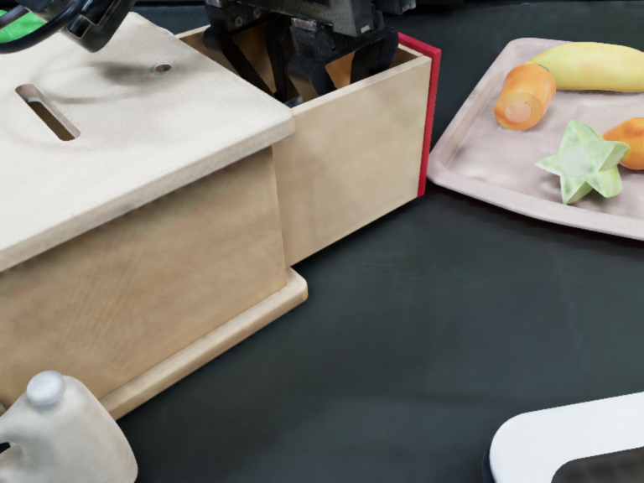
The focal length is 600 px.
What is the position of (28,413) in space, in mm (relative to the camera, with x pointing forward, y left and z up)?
(195, 96, -56)

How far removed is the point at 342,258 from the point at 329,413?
9.6cm

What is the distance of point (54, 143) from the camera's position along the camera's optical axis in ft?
0.739

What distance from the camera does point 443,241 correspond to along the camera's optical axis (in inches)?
13.18

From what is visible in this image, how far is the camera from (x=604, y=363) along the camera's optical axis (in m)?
0.270

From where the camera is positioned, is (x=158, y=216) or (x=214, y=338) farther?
(x=214, y=338)

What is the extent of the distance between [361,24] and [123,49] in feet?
0.396

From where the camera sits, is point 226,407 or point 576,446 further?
point 226,407

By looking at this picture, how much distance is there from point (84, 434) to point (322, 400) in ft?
0.332

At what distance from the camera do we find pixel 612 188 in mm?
326

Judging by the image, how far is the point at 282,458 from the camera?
0.245m

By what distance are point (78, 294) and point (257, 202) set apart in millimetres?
80

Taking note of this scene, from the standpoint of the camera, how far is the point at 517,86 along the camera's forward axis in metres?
0.389

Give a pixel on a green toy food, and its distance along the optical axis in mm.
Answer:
[578, 146], 328 mm

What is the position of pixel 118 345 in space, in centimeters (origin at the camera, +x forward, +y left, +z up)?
(24.7, 8.4, -4.3)

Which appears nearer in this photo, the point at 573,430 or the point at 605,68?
the point at 573,430

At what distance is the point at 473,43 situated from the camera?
1.690 ft

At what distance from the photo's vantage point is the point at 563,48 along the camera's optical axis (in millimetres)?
427
